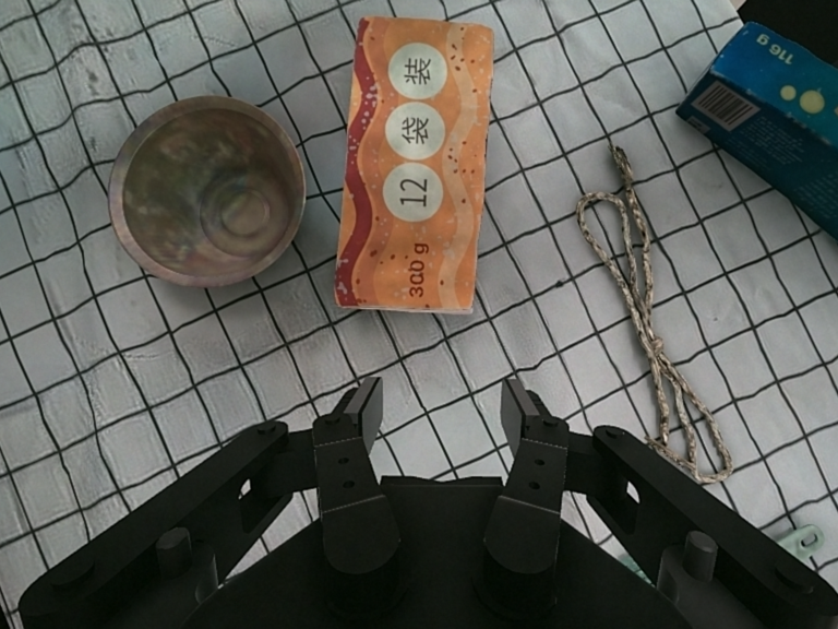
From the current fingertip position, the green brush located at (798, 536) is reached by moving 268 mm right, 147 mm down and 71 mm forward.
In camera coordinates, the bowl located at (216, 198) has a depth of 272 mm.
The along-axis distance from the fingertips to the knotted beige rope located at (654, 351) works out to 105 mm.
From the hand's current position, the blue cookie box located at (821, 169) is to the right.
For the TCP to aim directly at the bowl located at (216, 198), the required in-plane correction is 181 mm left and 106 mm up.
Right now, pixel (183, 101) is 268 mm from the gripper tips.
Measured at the fingertips, my distance to pixel (492, 292) is 136 mm.
